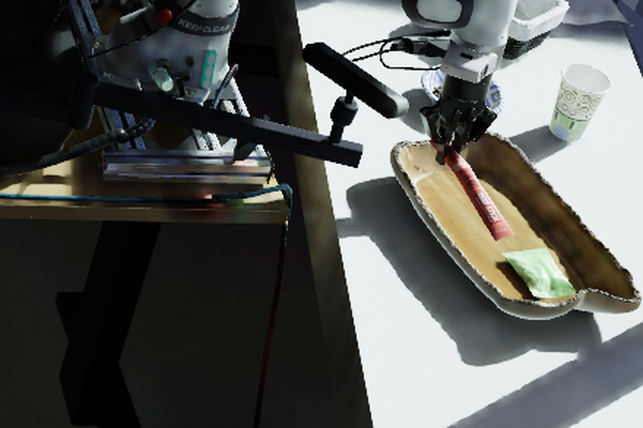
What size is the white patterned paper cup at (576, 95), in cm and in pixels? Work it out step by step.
Actual span ≈ 13.3 cm
Endpoints: (553, 134), (593, 67)
Span in pixels = √((593 − 553)² + (134 − 67)²) = 78 px
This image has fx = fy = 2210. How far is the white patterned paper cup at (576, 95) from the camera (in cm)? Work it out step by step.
Depth = focal length × actual span ÷ span in pixels = 2210 × 13.3 ÷ 78 = 376.8 cm
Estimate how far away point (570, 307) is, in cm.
336.4
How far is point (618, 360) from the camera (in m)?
3.385
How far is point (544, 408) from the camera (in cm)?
325.9
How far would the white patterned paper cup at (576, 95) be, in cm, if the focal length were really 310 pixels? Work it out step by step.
Depth = focal length × actual span ÷ span in pixels = 310 × 13.3 ÷ 78 = 52.9 cm
